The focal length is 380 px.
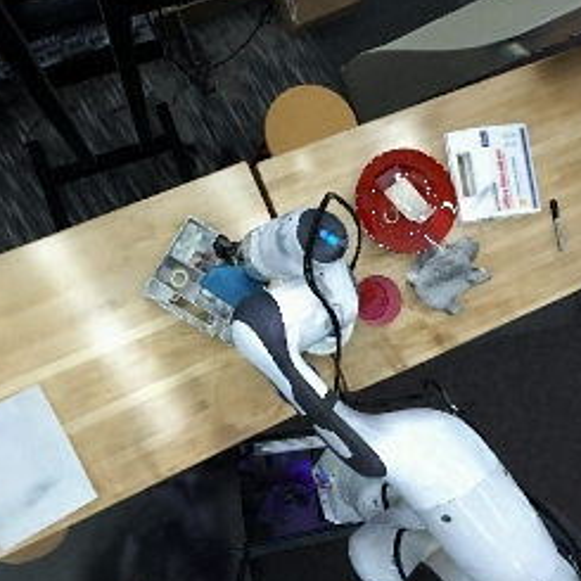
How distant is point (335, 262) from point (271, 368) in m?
0.151

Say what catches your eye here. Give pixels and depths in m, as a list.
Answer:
- grey cloth [439,271]: 0.972 m
- white packet [401,186]: 0.985 m
- white paper sheet [5,482]: 0.707 m
- red plate [439,181]: 1.009 m

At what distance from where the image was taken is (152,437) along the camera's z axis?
0.801m

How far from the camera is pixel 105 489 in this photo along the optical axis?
0.767m

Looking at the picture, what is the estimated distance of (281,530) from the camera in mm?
1094

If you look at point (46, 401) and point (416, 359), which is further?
point (416, 359)

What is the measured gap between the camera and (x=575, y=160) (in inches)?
45.12

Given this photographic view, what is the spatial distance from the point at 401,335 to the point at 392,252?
20.3 cm

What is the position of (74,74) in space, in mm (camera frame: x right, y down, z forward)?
(-669, -655, 1048)

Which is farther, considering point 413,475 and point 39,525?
point 39,525

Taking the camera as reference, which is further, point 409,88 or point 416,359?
point 409,88

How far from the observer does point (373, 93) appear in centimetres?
184.3

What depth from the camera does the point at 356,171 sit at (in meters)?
0.971

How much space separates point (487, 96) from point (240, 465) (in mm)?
1150

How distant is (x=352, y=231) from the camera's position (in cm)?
96.0

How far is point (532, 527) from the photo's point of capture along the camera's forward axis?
0.420 metres

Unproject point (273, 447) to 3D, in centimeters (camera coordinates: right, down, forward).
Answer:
(-6.6, 43.2, 105.1)

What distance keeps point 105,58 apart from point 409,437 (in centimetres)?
125.8
